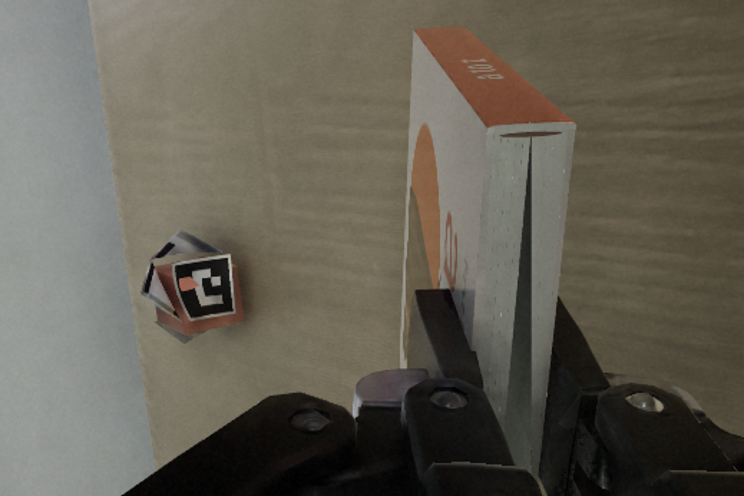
How far away is the small red block from the hand's fingertips (cm)? A rough figure will do.
Around 25 cm to the small red block.
how far in front of the tool tip is the point at column 10, row 268, along the approach
[cm] A rough figure will do.
Estimated 36 cm.
Left or right: where is the point at column 177, row 49 relative to the jaws?
Pretty sure it's left.
How far left/right must the TCP travel to sit in line with the point at column 10, row 268 (cm)? A rough figure will do.
Maybe 20 cm to the left.
I need the approach-axis distance from the fingertips to the point at column 177, row 49. [cm] A rough figure will do.
About 28 cm along the axis.
